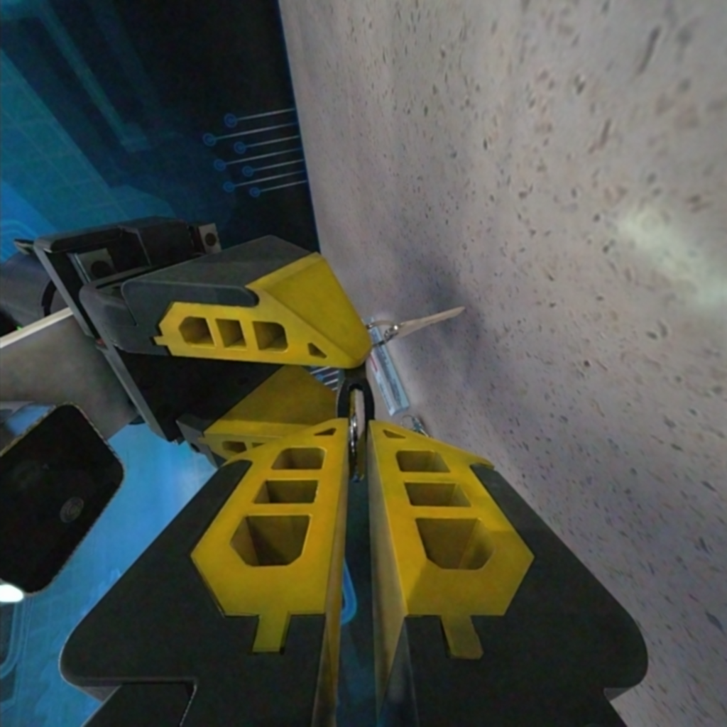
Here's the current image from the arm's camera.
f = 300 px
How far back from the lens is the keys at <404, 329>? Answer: 139 millimetres
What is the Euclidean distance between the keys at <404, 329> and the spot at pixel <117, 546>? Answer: 703 millimetres
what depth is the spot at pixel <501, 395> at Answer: 151 millimetres
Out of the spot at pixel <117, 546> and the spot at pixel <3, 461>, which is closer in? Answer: The spot at pixel <3, 461>
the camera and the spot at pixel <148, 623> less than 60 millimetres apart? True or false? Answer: True
